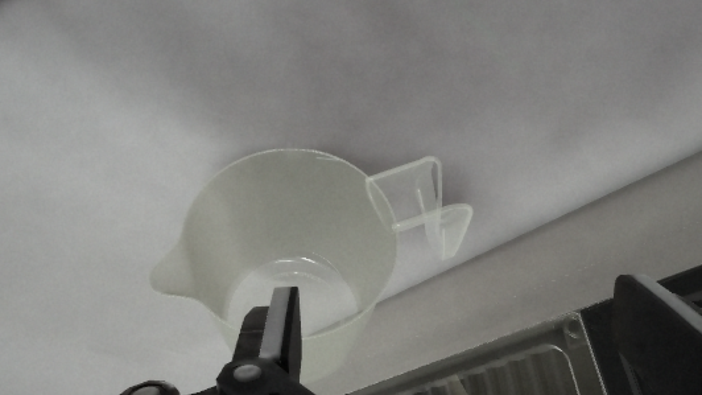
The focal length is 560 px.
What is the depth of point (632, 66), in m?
0.201
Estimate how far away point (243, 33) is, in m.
0.188
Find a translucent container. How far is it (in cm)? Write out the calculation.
Position in the image: (337, 239)
Edges: (233, 161), (374, 305)
Apparent span = sqrt((374 - 233)^2 + (305 - 161)^2) = 202 px
True span ≈ 9.2 cm
Distance = focal length * true span / apparent span = 560 * 9.2 / 202 = 25.5 cm
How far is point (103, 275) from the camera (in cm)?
31.0
